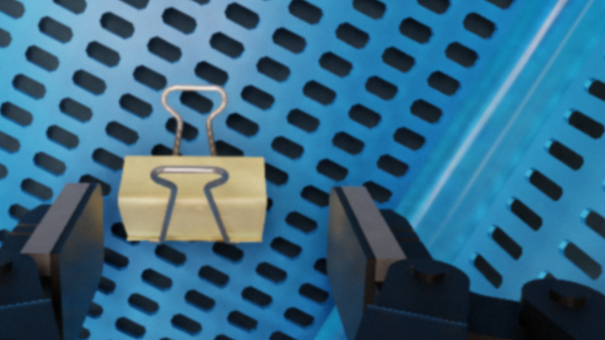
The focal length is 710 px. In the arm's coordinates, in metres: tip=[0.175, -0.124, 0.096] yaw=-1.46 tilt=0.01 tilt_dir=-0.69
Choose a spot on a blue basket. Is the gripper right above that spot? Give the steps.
Blue basket: pixel (537, 75)
Where the gripper would land: (214, 220)
Error right in the picture ≈ 0.071 m
Error up in the picture ≈ 0.031 m
Picture right, in the arm's axes = (cos(yaw), sin(yaw)) = (cos(-1.46), sin(-1.46)) = (0.111, -0.994)
Picture up, in the arm's axes = (-sin(yaw), cos(yaw)) = (0.994, 0.111)
Move = error right * picture right + error up * picture up = 0.071 * (0.111, -0.994) + 0.031 * (0.994, 0.111) = (0.039, -0.067) m
New position = tip + move = (0.175, -0.124) + (0.039, -0.067) = (0.214, -0.191) m
Distance to move = sqrt(0.039^2 + (-0.067)^2) = 0.078 m
Lined up (within 0.02 m)? 0.078 >= 0.02, so no
